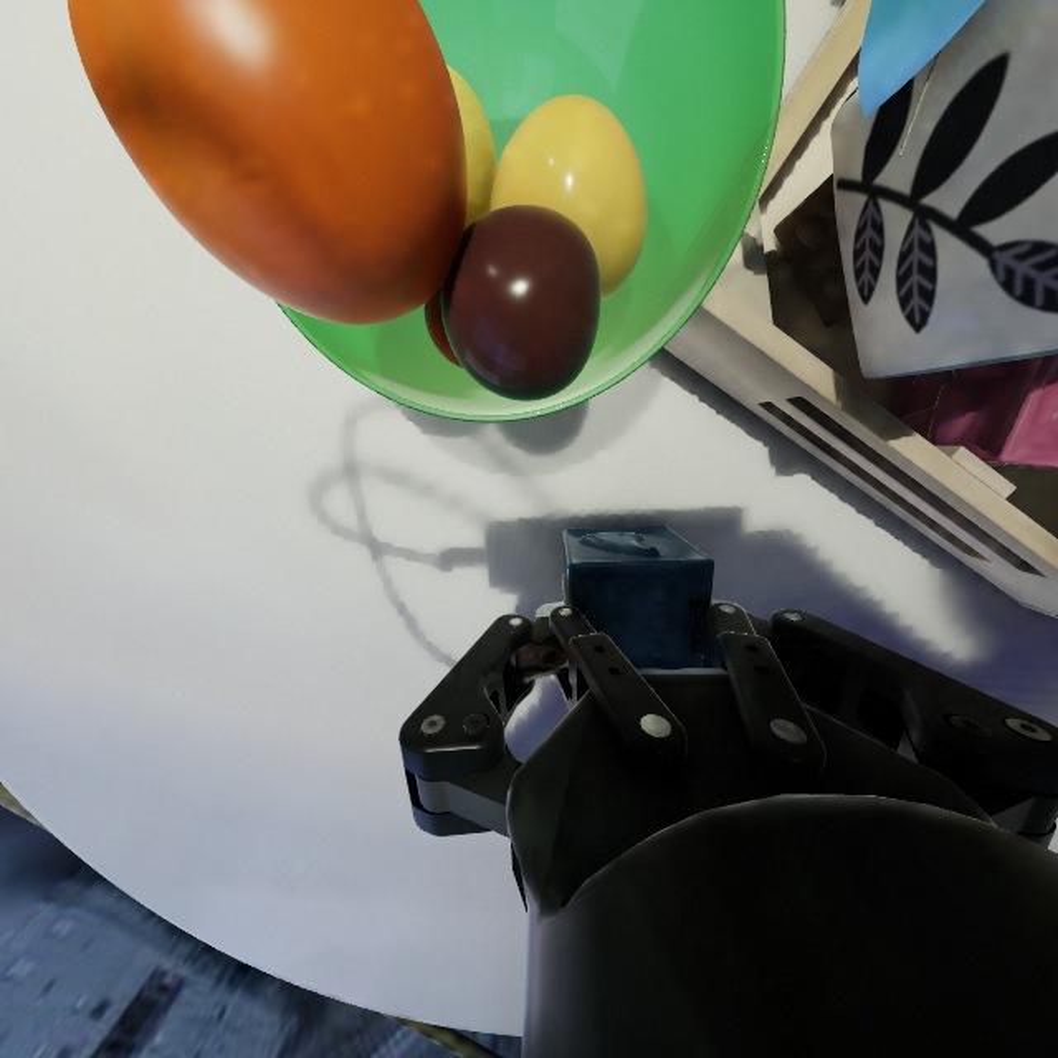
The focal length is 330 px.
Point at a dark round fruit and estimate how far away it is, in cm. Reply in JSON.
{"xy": [524, 316], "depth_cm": 9.1}
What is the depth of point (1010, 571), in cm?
16.6
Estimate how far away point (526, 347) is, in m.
0.096
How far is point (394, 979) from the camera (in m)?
0.334
